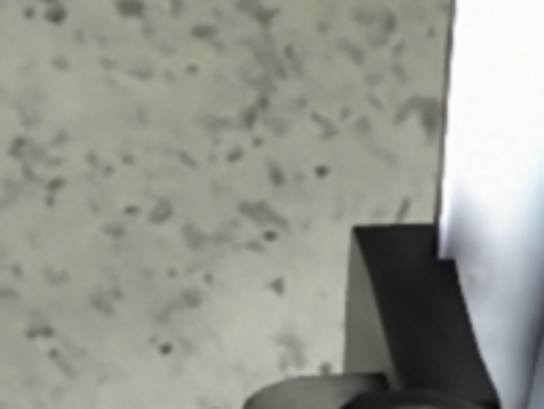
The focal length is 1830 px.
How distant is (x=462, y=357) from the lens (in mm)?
140

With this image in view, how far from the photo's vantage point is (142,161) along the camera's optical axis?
30.4cm

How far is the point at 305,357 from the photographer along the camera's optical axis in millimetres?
316

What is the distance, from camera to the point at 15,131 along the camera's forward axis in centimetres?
30.2

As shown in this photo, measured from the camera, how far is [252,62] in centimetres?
30.1

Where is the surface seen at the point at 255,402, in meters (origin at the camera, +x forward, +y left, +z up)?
(0.138, 0.001, -0.015)

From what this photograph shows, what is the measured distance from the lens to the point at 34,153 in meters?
0.303

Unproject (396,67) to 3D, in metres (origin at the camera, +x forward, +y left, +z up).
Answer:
(0.303, -0.021, 0.023)

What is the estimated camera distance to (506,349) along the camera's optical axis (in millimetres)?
164

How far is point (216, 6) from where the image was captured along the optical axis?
0.978ft

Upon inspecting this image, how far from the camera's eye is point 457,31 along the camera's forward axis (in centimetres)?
14.3
